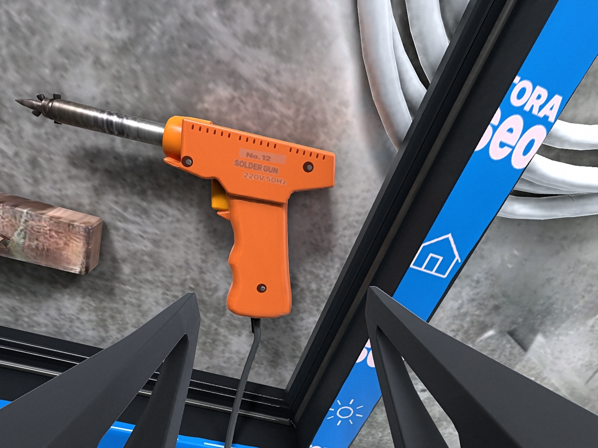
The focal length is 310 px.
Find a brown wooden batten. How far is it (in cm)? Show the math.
Position in the image: (53, 247)
Opposite edges: (40, 264), (54, 205)
Span in the image = sqrt((54 - 40)**2 + (264 - 205)**2) = 61 px
Actual span ~ 4.3 cm
Depth = focal length * actual span / span in the image = 310 * 4.3 / 61 = 21.9 cm
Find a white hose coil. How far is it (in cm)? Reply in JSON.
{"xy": [393, 81], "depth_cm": 17.8}
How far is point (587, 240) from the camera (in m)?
0.26
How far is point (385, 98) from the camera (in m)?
0.18
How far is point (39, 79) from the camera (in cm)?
19.1
